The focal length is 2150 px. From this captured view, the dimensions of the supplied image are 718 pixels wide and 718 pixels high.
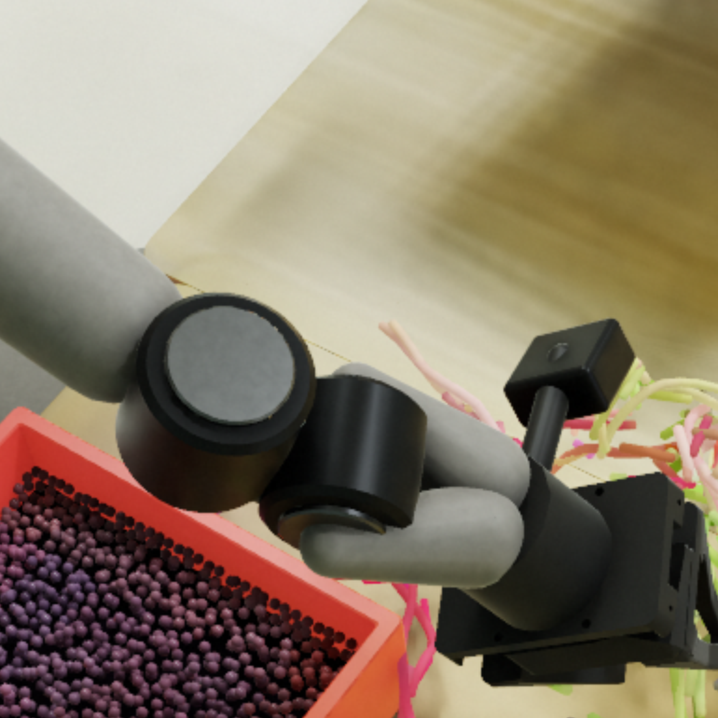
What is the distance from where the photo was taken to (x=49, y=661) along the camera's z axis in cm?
98.6

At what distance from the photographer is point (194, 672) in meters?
0.97

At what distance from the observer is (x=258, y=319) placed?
0.75 meters

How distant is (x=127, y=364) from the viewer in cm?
75.0

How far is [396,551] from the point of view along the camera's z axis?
2.545 ft

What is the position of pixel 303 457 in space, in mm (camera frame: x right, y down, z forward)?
(-20, 36, 771)

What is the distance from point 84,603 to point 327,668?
134mm

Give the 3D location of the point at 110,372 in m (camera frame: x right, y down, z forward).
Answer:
(-0.087, 0.005, 0.750)

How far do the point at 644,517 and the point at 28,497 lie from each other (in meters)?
0.36

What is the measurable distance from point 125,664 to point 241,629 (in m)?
0.06

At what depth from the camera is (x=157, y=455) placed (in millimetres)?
749

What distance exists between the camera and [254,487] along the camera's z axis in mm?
768

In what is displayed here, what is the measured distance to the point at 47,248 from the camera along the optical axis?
2.455ft

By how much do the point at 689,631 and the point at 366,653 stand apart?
16.6 centimetres

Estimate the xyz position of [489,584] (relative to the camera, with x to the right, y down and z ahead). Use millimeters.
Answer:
(49, 84, 798)

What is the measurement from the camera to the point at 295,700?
959 millimetres
